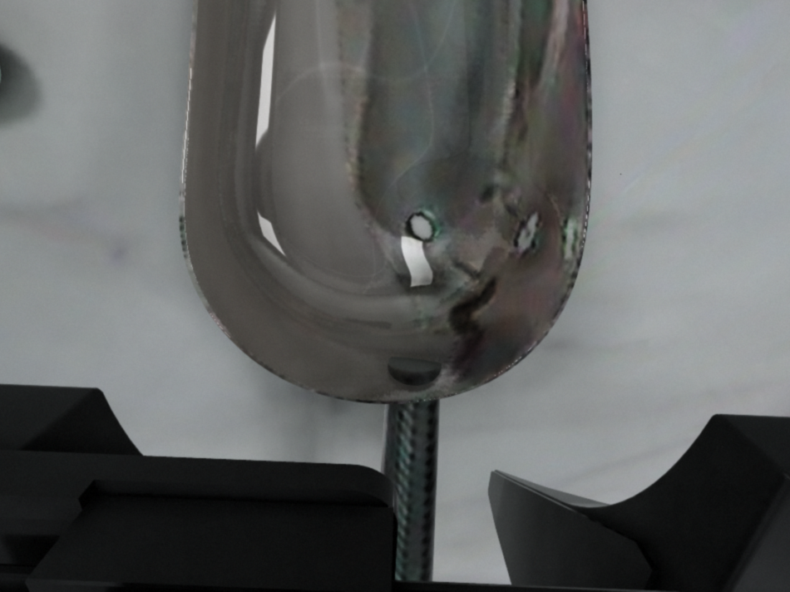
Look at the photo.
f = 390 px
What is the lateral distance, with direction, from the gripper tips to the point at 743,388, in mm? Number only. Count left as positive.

-171

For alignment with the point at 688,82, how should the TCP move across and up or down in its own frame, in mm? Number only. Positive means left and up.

-98, 138

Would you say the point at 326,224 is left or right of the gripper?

left

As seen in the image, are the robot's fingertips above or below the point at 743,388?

Below

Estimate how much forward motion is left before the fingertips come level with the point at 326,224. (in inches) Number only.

0.7

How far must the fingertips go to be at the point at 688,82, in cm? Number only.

17.3

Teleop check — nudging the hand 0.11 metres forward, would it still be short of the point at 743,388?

No

